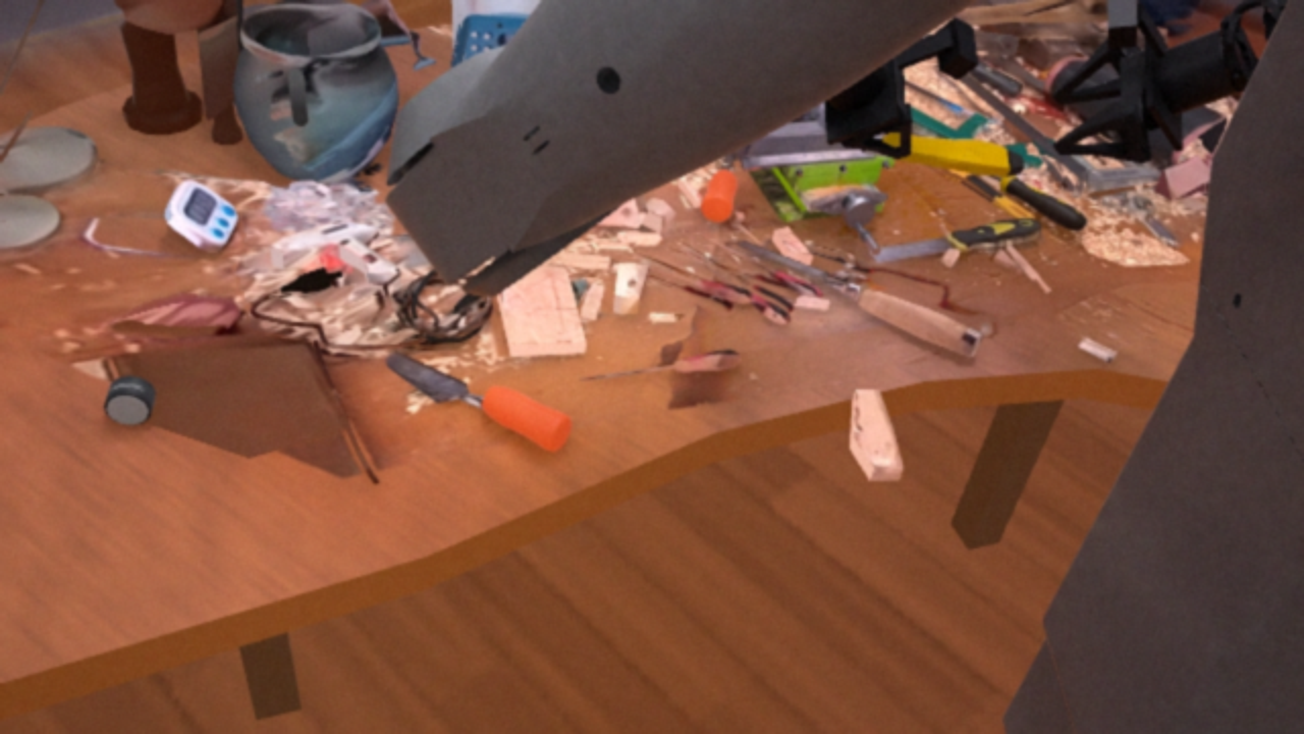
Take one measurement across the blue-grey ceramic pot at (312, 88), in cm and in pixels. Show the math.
True span ≈ 16.3 cm
Edge pixels: (234, 90), (398, 90)
Apparent span = 398 − 234 = 164 px
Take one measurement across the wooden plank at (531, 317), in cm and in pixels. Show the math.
True span ≈ 7.3 cm
Edge pixels: (503, 324), (576, 307)
Apparent span = √((576 − 503)² + (324 − 307)²) = 75 px
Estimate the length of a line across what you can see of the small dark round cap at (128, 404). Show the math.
True span ≈ 4.1 cm
Edge pixels: (122, 424), (138, 377)
Apparent span = √((138 − 122)² + (424 − 377)²) = 50 px
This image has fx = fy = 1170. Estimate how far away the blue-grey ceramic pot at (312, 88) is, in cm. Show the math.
Distance = focal length × true span ÷ apparent span = 1170 × 16.3 ÷ 164 = 116.3 cm
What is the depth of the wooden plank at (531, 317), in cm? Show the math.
Distance = focal length × true span ÷ apparent span = 1170 × 7.3 ÷ 75 = 113.9 cm
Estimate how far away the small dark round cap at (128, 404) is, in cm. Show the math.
Distance = focal length × true span ÷ apparent span = 1170 × 4.1 ÷ 50 = 95.9 cm
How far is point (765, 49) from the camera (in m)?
0.426
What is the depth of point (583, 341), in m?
1.080
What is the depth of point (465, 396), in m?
1.022
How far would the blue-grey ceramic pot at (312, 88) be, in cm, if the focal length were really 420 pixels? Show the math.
Distance = focal length × true span ÷ apparent span = 420 × 16.3 ÷ 164 = 41.7 cm
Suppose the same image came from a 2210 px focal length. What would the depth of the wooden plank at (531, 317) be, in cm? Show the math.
Distance = focal length × true span ÷ apparent span = 2210 × 7.3 ÷ 75 = 215.1 cm
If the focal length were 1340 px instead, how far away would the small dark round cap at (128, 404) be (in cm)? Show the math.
Distance = focal length × true span ÷ apparent span = 1340 × 4.1 ÷ 50 = 109.9 cm
